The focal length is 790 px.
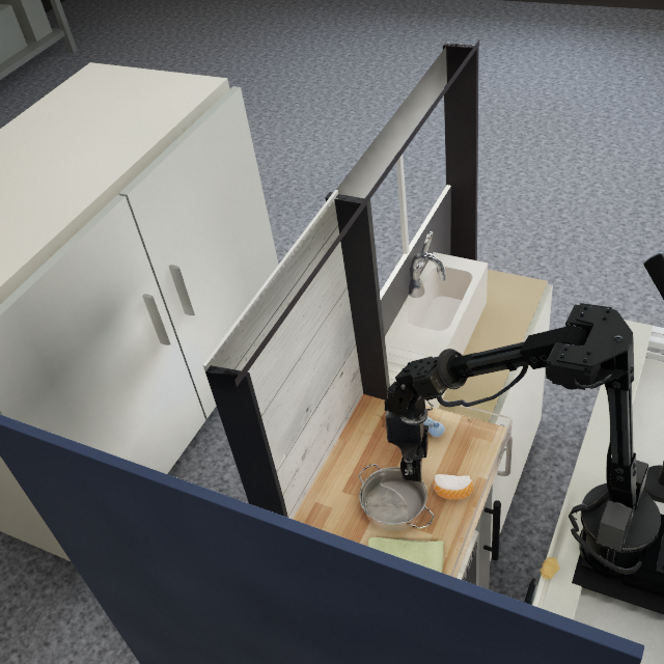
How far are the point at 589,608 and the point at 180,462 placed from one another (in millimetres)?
1139

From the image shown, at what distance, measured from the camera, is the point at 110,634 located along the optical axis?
1.636 metres

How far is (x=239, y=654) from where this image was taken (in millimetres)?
1160

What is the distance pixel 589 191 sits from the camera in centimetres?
252.7

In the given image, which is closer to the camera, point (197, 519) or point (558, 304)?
point (197, 519)

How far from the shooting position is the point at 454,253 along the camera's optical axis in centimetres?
163.6

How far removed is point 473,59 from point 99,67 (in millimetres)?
1016

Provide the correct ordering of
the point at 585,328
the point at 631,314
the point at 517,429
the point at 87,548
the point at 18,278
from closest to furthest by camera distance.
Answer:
the point at 585,328 < the point at 87,548 < the point at 18,278 < the point at 517,429 < the point at 631,314

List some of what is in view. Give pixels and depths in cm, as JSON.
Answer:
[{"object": "toy sushi", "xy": [451, 490], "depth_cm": 113.2}, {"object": "silver metal pot", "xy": [394, 512], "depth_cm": 114.6}]

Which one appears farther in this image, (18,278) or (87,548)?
(18,278)

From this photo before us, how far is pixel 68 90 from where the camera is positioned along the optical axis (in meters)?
1.852

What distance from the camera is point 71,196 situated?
1515mm

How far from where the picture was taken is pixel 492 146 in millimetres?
2783

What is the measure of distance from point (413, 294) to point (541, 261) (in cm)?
99.8

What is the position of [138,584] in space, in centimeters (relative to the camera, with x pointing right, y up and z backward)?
(-28.0, -36.6, -114.6)

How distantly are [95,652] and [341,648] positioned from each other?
0.857 metres

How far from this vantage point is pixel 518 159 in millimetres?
2707

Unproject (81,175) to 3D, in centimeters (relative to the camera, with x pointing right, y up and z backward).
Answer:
(-49.5, 30.9, -156.6)
